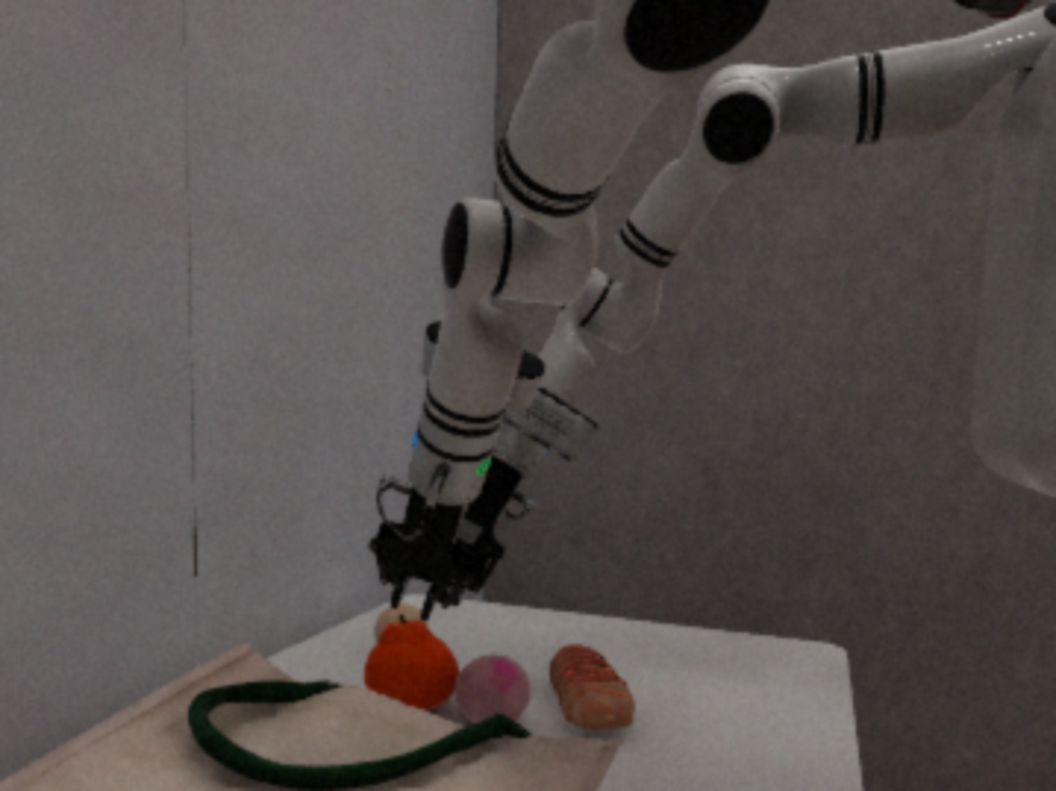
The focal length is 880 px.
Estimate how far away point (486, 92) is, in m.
1.477
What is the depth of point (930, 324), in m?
1.380
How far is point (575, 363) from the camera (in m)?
0.864
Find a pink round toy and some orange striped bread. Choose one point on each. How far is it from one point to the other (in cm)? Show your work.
Pink round toy: at (495, 689), depth ≈ 75.8 cm
Orange striped bread: at (583, 677), depth ≈ 80.1 cm
Difference in the image plane ≈ 8.2 cm
Depth difference = 80.1 - 75.8 = 4.3 cm
Distance = sqrt(difference in the image plane^2 + depth difference^2) = sqrt(8.2^2 + 4.3^2) = 9.3 cm
